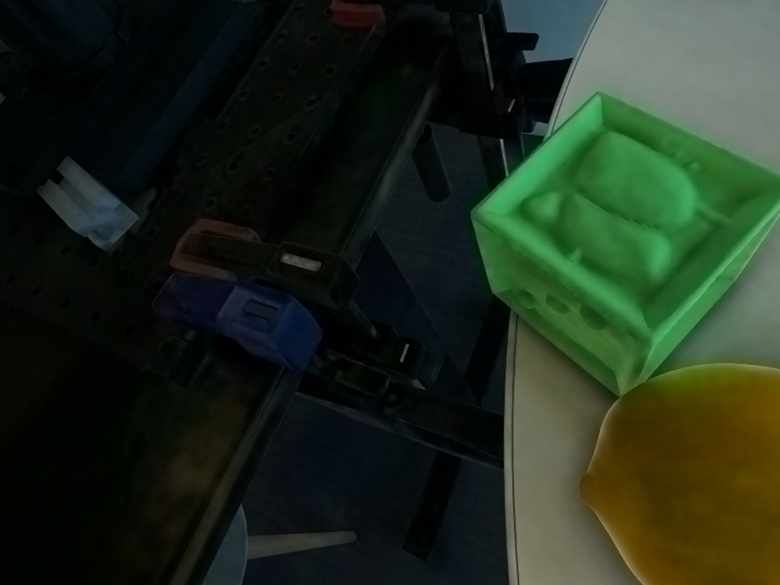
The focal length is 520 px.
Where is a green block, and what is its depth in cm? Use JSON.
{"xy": [595, 252], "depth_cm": 12.8}
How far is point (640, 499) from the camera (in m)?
0.108
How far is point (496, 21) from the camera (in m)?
0.331
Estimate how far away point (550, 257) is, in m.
0.130
